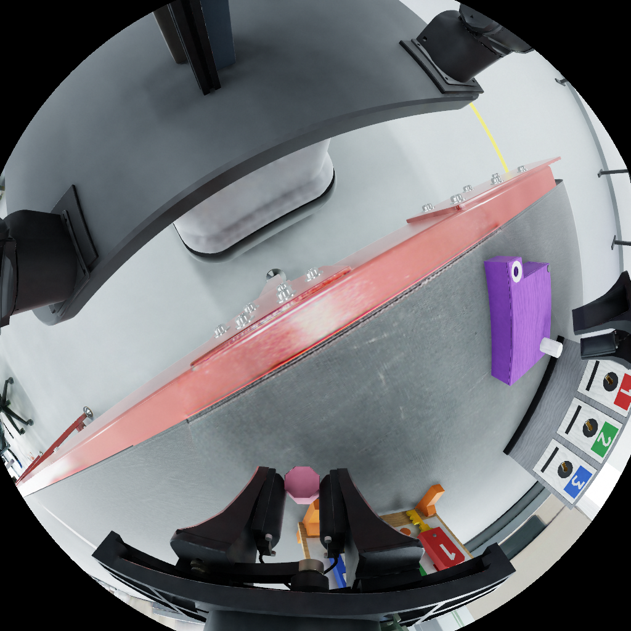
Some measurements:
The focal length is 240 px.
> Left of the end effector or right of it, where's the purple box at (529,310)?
right
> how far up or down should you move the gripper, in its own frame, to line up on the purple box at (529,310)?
up by 0.10 m
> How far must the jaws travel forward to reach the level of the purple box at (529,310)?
approximately 0.06 m
